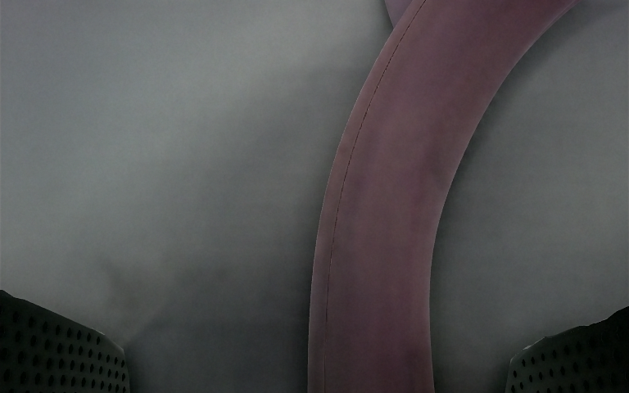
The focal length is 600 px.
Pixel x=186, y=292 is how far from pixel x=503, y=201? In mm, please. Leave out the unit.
55
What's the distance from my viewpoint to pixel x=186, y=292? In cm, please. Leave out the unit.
9.5
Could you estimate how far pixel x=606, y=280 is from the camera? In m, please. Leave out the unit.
0.096
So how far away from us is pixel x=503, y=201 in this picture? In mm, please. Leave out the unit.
101
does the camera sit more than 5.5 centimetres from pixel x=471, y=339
yes
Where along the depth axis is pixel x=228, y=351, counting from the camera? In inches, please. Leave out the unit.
3.6
